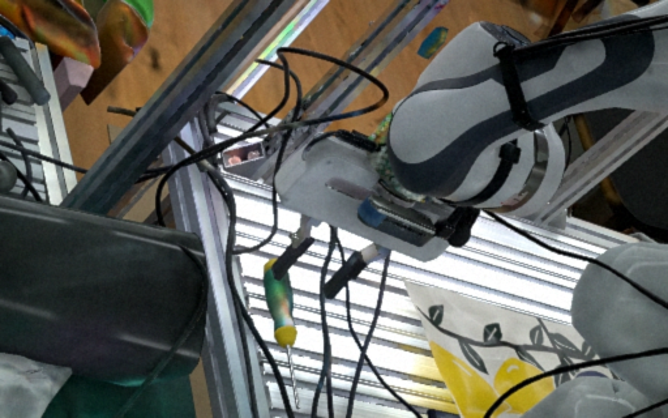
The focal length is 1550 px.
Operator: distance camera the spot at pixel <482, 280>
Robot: 6.1 feet.
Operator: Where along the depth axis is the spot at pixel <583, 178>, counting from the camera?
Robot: 6.5 feet.
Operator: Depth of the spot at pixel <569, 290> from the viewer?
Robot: 6.5 feet.
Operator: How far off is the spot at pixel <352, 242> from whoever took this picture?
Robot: 5.7 feet.
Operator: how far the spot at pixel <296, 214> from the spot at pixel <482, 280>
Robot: 0.9 feet.
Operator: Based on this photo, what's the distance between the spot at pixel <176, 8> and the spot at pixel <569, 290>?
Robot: 5.4 feet.
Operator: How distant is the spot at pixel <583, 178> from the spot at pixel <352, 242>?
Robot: 1.2 feet.
